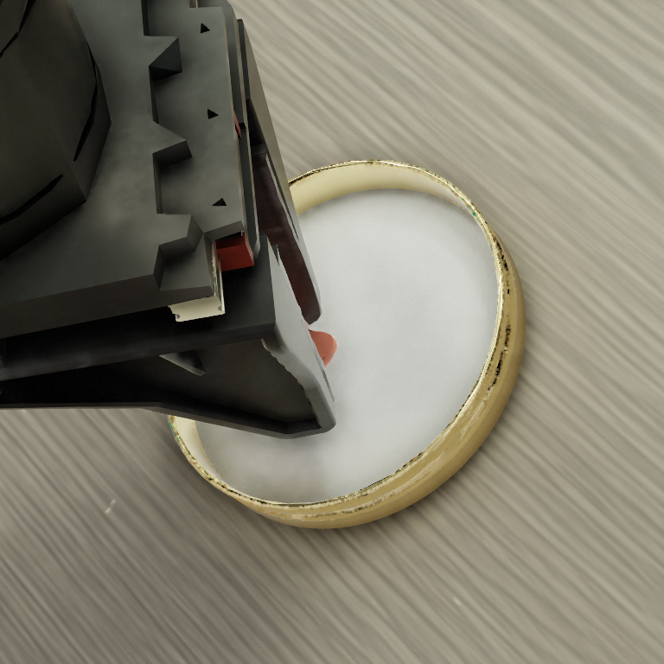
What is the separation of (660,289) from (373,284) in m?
0.07

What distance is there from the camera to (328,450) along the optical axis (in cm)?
53.1

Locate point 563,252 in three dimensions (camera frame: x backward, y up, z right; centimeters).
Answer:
(-52.8, 1.7, 5.1)

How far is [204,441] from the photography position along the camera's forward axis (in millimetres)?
548

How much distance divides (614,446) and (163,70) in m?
0.13

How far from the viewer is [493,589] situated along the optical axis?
0.50 metres

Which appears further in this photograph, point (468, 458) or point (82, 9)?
point (468, 458)

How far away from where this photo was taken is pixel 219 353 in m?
0.49

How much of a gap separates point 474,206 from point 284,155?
6.7 centimetres

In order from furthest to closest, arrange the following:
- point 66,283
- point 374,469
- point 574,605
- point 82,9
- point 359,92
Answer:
1. point 359,92
2. point 374,469
3. point 574,605
4. point 82,9
5. point 66,283

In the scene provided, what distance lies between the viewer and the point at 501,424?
20.34 inches

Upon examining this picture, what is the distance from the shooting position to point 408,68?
1.870ft

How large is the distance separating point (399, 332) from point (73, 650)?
0.338 ft

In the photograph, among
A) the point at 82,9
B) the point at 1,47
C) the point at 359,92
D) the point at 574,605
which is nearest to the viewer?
the point at 1,47

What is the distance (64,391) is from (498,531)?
0.318ft

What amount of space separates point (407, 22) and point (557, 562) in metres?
0.15

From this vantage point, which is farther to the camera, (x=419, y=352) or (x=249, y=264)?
(x=419, y=352)

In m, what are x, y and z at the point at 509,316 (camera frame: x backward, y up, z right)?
(-0.517, 0.003, 0.038)

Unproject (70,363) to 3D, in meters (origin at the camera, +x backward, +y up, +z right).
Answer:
(-0.447, -0.006, -0.049)

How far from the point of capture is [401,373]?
0.53m

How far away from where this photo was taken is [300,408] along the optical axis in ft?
1.68

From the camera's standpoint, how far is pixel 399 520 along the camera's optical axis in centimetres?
51.8

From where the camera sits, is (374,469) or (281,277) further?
(374,469)
